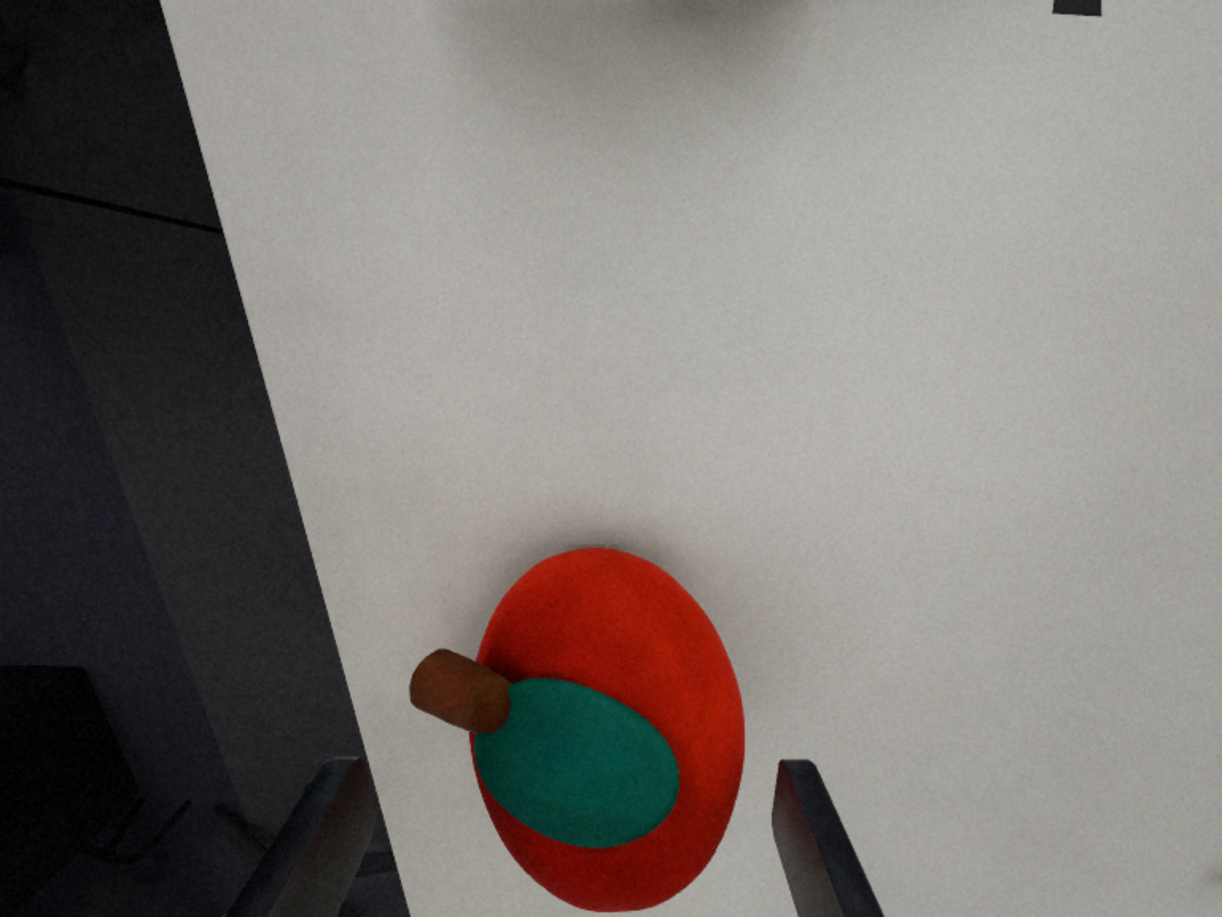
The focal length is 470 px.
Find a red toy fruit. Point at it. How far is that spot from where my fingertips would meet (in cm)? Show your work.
Where the fingertips would meet: at (576, 733), depth ≈ 11.3 cm
Red toy fruit: at (619, 698), depth ≈ 9.3 cm
Forward = object depth - fingertip depth = 9.3 - 11.3 = -2.0 cm
Right of the fingertips ≈ 1.0 cm
Down from the fingertips ≈ -1.9 cm
Distance = √(forward² + right² + down²) = √((-2.0)² + 1.0² + (-1.9)²) = 2.9 cm
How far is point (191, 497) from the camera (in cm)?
104.2
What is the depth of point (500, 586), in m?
0.15
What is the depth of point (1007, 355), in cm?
12.2
